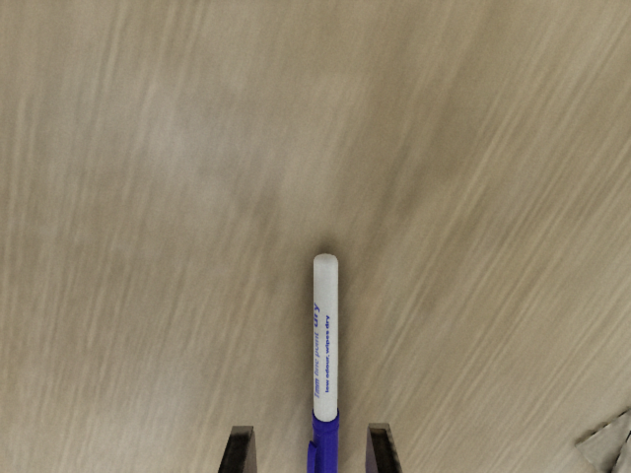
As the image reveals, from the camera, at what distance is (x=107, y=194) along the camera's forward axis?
0.371 ft

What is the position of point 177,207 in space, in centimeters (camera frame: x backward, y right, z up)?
(-11.4, -5.8, 1.2)

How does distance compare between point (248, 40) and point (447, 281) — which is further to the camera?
point (447, 281)

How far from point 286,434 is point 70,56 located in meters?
0.189

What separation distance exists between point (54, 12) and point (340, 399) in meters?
0.197

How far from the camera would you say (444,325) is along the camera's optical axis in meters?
0.125

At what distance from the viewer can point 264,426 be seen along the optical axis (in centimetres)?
13.9

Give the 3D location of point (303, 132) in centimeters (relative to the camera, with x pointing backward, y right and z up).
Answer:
(-10.7, -0.5, 4.1)

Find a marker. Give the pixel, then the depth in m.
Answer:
[327,412], 0.122 m

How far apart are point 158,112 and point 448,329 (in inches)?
6.05

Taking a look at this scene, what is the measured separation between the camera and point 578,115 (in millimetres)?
104

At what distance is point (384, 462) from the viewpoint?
0.250 feet

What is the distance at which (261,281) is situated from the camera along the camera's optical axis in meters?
0.121

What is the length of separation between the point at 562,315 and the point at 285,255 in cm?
12.8

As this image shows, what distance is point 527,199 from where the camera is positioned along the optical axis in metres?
0.112

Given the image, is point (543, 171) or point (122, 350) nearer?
point (543, 171)

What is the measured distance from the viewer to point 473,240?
116 millimetres
